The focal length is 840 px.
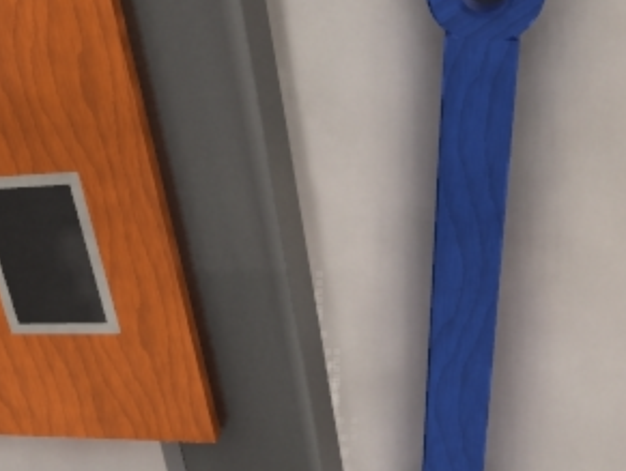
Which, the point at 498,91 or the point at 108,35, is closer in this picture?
the point at 498,91

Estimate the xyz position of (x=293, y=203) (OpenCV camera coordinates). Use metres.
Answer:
(-0.004, -0.008, 0.193)

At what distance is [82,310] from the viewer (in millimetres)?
215

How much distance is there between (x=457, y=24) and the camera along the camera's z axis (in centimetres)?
15.5

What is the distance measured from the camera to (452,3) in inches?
6.04

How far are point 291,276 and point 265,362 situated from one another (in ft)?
0.09

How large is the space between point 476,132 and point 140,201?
0.08 m

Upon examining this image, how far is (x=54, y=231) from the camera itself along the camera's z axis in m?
0.21

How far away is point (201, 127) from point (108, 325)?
5.9 centimetres

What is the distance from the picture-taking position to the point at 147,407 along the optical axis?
0.736ft

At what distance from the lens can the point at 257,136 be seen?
188mm

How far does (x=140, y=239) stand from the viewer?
20.1 cm

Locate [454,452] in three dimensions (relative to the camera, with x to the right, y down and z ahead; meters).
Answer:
(0.032, 0.049, 0.199)

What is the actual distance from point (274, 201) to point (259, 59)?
3.4cm

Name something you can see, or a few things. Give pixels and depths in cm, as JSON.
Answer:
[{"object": "blue brace", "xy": [463, 390], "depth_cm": 19.1}]

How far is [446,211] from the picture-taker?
0.566 ft

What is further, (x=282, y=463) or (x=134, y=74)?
(x=282, y=463)
